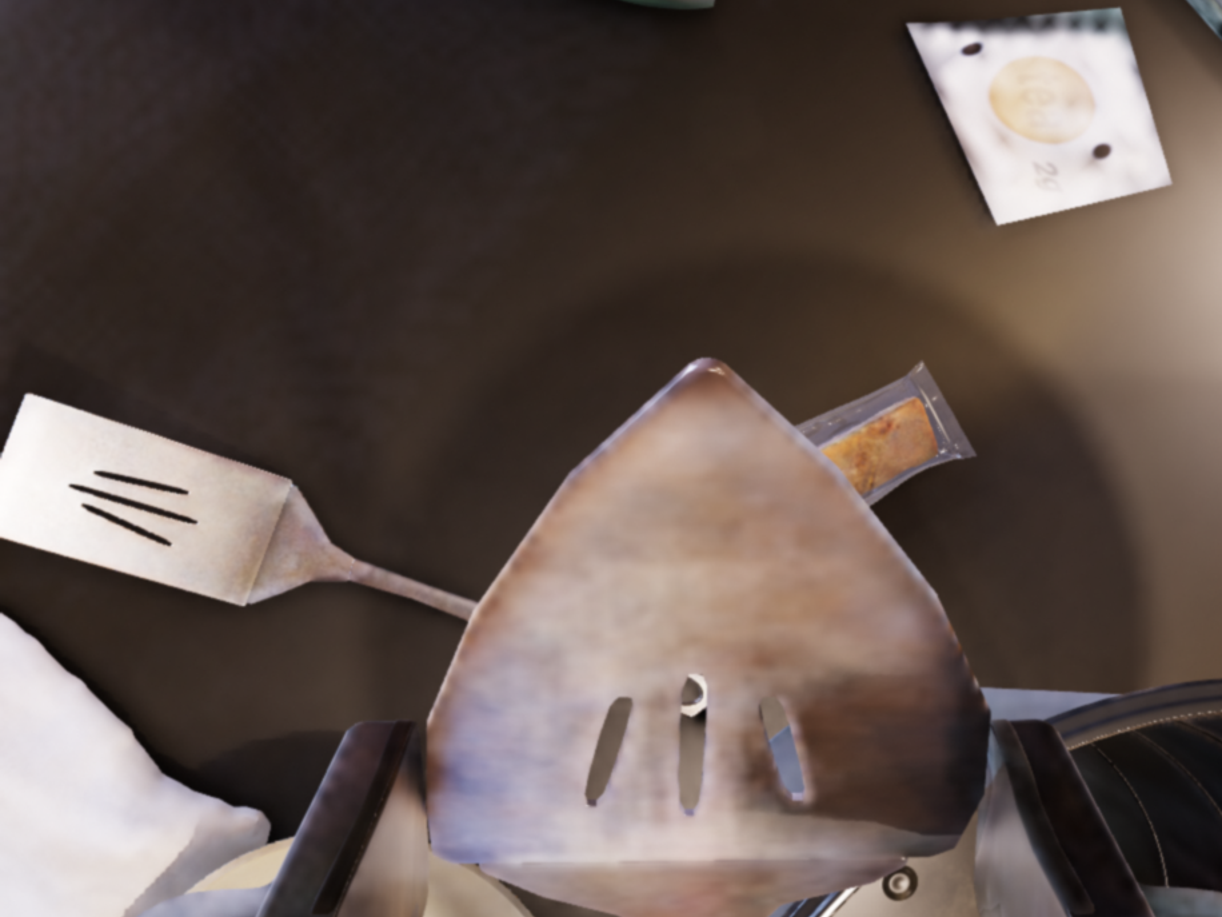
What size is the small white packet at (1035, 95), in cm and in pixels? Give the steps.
Actual size ≈ 8.2 cm
Opposite edges: (1013, 17), (1069, 208)
Apparent size = √((1069 − 1013)² + (208 − 17)²) = 199 px
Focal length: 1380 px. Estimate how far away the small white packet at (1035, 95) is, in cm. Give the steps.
Distance from the camera = focal length × actual size ÷ apparent size = 1380 × 8.2 ÷ 199 = 56.9 cm
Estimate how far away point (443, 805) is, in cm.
14.2
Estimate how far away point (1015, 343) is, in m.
0.58
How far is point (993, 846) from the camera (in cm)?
13.6
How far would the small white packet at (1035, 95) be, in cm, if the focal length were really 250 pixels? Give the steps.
Distance from the camera = focal length × actual size ÷ apparent size = 250 × 8.2 ÷ 199 = 10.3 cm
